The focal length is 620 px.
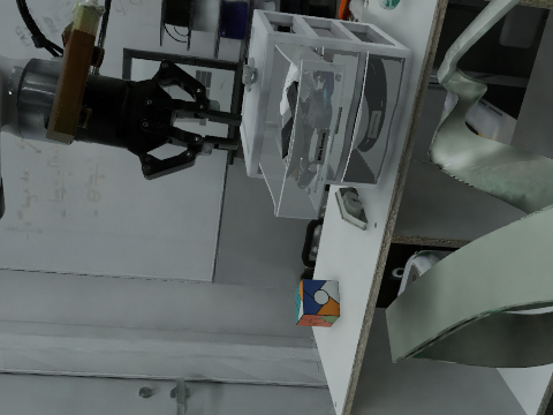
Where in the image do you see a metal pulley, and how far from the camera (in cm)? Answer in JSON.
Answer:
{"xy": [251, 73], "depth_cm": 76.1}

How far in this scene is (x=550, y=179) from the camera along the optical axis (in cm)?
27.2

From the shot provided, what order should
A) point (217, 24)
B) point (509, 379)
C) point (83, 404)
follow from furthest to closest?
point (83, 404)
point (217, 24)
point (509, 379)

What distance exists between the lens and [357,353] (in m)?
0.855

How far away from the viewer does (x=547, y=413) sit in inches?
67.26

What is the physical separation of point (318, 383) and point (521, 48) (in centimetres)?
111.7

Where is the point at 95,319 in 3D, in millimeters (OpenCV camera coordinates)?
(-549, 340, 1855)

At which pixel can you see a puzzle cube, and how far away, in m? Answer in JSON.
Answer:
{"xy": [318, 294], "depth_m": 0.952}

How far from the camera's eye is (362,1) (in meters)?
1.225

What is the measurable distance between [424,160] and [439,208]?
113.7 cm

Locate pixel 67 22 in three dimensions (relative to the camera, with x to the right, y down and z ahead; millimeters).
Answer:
(-575, -508, 1682)

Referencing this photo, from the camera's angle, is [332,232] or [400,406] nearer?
[400,406]

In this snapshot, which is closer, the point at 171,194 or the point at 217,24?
the point at 217,24

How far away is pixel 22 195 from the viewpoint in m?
1.898

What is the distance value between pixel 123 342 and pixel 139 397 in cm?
16.1

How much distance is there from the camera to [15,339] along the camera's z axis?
1.746 m

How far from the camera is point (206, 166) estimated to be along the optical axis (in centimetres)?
191.8

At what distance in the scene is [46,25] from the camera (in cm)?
168.0

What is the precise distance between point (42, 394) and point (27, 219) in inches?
21.65
